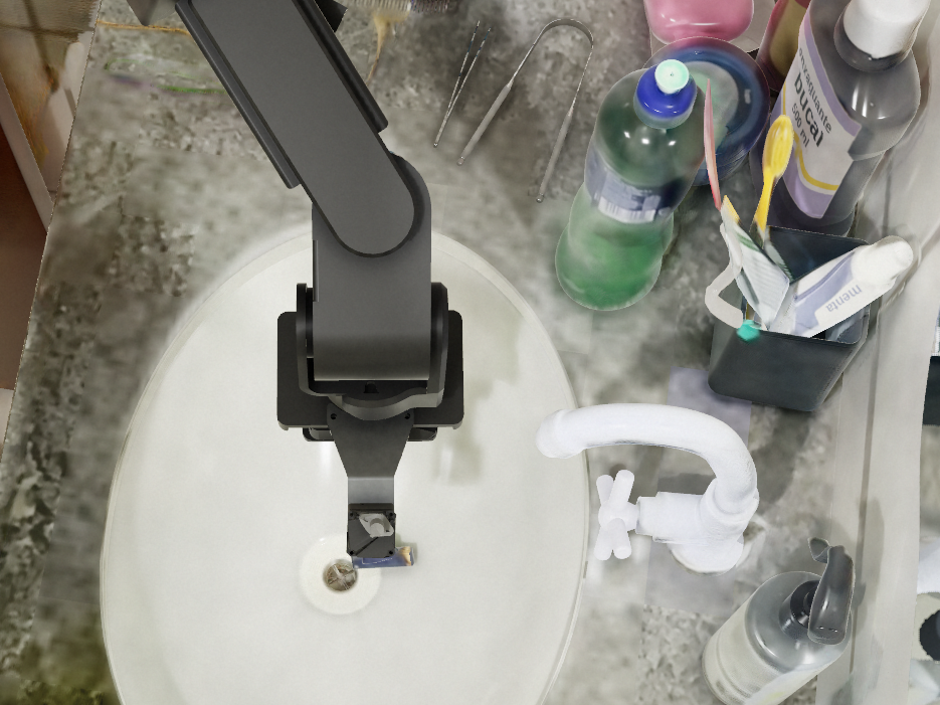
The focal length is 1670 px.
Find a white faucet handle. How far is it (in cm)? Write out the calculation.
Location: (611, 516)
Edge pixels: (615, 555), (617, 472)
Apparent size = √((617 − 615)² + (555 − 472)²) = 83 px
Real size ≈ 4.4 cm
Distance from the camera = focal length × real size ÷ apparent size = 1670 × 4.4 ÷ 83 = 88.5 cm
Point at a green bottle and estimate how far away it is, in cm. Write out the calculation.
Location: (624, 255)
Edge pixels: (584, 178), (677, 206)
Apparent size = √((677 − 584)² + (206 − 178)²) = 97 px
Real size ≈ 5.0 cm
Distance from the camera = focal length × real size ÷ apparent size = 1670 × 5.0 ÷ 97 = 86.1 cm
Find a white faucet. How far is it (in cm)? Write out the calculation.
Location: (691, 517)
Edge pixels: (637, 507), (742, 536)
Apparent size = √((742 − 637)² + (536 − 507)²) = 109 px
Real size ≈ 5.7 cm
Distance from the camera = focal length × real size ÷ apparent size = 1670 × 5.7 ÷ 109 = 87.3 cm
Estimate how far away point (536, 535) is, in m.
1.035
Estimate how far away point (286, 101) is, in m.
0.774
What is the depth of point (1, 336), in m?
1.738
